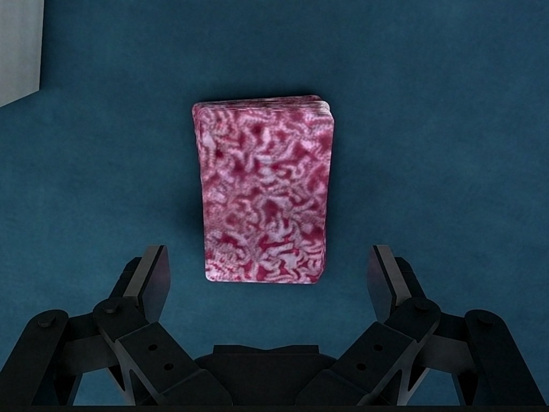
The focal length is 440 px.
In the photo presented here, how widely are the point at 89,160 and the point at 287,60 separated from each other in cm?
10.5

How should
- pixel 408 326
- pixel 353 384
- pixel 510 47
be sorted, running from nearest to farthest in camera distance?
1. pixel 353 384
2. pixel 408 326
3. pixel 510 47

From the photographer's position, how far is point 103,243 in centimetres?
23.2

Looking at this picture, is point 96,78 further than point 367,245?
No

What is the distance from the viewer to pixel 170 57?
191 mm

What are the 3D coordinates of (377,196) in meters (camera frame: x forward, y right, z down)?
(0.221, 0.052, -0.005)

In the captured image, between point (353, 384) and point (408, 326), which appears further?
point (408, 326)

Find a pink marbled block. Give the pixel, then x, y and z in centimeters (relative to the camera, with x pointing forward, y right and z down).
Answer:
(245, 197), at (20.2, -1.3, -0.4)

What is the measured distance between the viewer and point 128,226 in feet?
0.75

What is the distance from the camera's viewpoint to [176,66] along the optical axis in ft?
0.63

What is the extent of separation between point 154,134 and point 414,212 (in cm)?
13.4

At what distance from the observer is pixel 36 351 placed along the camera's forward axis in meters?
0.13

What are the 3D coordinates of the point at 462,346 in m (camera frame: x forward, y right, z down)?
(0.138, 0.059, 0.044)

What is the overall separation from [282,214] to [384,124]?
2.48 inches

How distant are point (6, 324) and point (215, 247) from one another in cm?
14.2

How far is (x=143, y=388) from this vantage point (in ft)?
0.43

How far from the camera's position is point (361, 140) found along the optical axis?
208 millimetres

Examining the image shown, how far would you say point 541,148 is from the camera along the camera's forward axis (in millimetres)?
210
